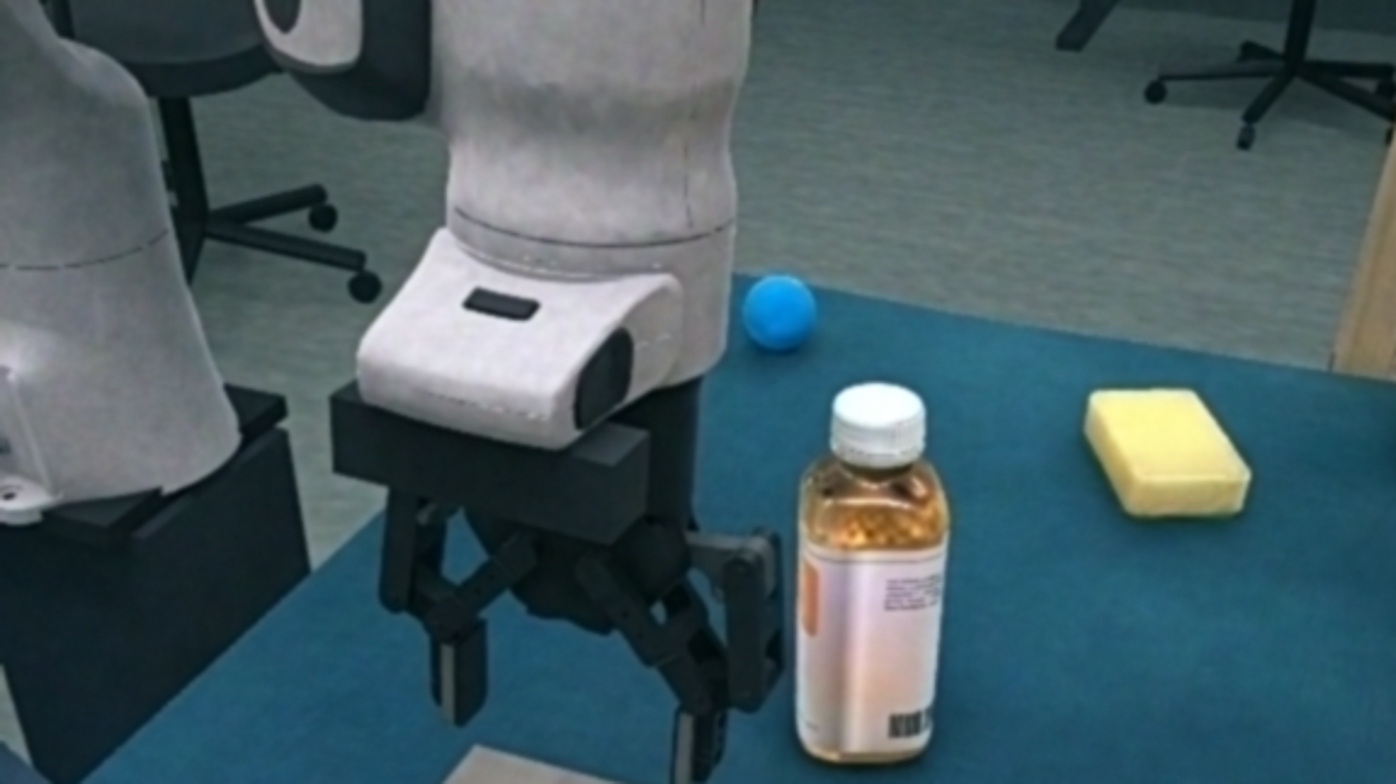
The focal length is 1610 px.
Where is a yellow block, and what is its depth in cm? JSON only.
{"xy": [1149, 450], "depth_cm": 95.4}
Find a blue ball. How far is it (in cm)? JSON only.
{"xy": [768, 304], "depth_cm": 109.7}
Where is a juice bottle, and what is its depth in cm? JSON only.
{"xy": [848, 537], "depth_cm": 68.2}
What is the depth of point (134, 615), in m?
0.95
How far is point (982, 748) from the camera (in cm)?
77.0
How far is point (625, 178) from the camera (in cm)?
45.0
